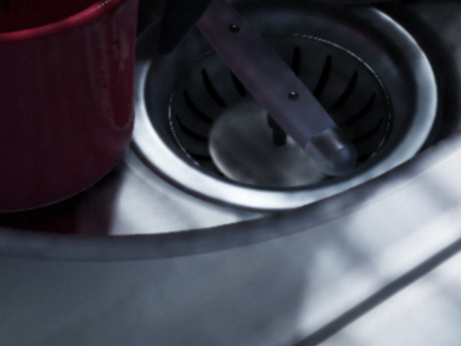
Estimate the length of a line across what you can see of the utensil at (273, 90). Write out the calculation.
Physical size ≈ 1.6 cm
Opposite edges: (260, 103), (294, 73)
Apparent size = √((294 - 260)² + (103 - 73)²) = 45 px
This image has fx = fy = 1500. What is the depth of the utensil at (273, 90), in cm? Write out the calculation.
Distance from the camera = focal length × physical size / apparent size = 1500 × 1.6 / 45 = 53.3 cm
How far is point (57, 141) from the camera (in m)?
0.451
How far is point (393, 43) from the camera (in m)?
0.539
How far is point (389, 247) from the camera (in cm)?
22.5
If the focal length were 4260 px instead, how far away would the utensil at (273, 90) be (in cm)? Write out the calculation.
Distance from the camera = focal length × physical size / apparent size = 4260 × 1.6 / 45 = 151.5 cm
